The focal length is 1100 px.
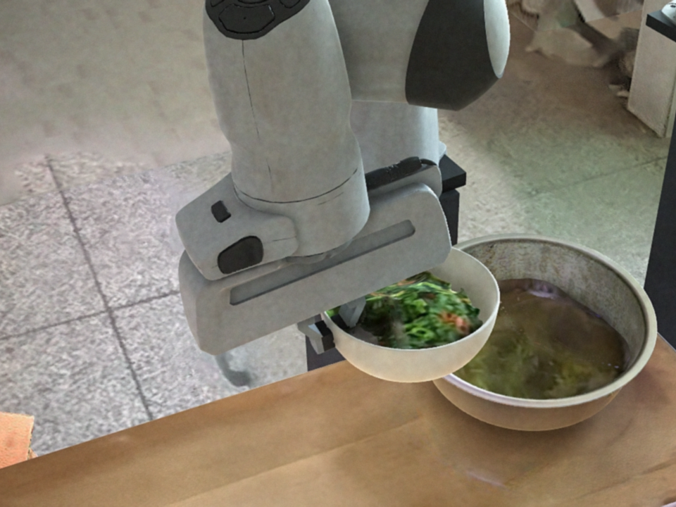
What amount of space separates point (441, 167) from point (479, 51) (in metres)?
0.563

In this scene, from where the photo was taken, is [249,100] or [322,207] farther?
[322,207]

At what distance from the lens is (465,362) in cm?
83.6

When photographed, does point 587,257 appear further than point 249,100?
Yes

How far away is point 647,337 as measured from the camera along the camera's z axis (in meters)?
0.961

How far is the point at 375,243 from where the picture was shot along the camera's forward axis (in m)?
0.791

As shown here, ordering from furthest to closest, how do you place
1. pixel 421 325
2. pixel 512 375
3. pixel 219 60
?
pixel 512 375
pixel 421 325
pixel 219 60

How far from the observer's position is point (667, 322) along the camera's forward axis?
1.779 meters

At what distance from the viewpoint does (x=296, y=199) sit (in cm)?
70.9

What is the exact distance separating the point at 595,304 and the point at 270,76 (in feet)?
1.705

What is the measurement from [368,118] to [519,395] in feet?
1.154

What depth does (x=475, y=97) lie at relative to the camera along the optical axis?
73.8 centimetres

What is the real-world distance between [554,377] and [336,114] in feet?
1.361

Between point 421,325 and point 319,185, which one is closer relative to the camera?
point 319,185

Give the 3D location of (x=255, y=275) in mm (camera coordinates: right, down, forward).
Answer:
(-55, 15, 747)

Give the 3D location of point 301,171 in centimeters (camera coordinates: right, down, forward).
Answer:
(-2.3, -5.2, 70.1)

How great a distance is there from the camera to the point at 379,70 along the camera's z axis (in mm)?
725

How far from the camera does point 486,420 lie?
95.8 centimetres

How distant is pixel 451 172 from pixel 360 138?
0.135m

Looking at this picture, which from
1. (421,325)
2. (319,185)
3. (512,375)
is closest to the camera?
(319,185)

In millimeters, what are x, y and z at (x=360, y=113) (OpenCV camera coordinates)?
(23, -147, 1164)

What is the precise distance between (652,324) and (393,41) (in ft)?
1.343

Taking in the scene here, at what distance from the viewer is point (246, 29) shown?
2.125 ft
